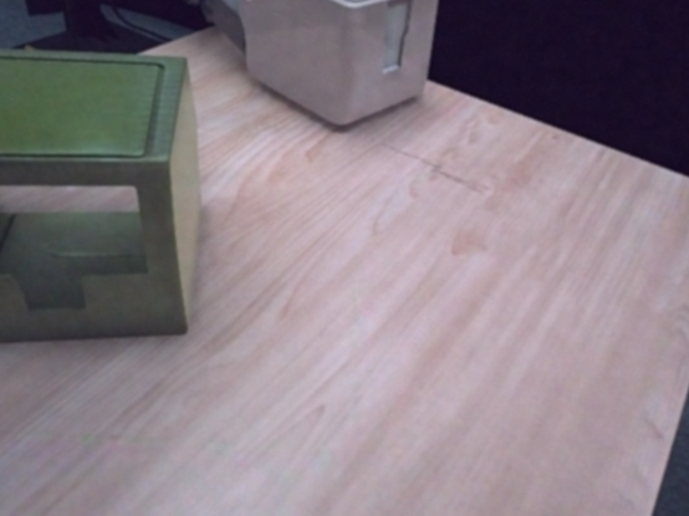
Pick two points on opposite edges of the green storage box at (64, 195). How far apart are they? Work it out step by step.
Real size ≈ 17.3 cm
Endpoints: (64, 50), (64, 340)
Size in the image = 340 - 50 = 290 px
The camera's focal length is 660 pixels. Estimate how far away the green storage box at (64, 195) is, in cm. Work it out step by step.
Depth = focal length × real size / size in the image = 660 × 17.3 / 290 = 39.4 cm
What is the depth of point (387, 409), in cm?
38.1
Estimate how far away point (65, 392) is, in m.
0.36
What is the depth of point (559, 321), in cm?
45.8
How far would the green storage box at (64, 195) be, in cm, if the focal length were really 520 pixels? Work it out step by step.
Depth = focal length × real size / size in the image = 520 × 17.3 / 290 = 31.0 cm
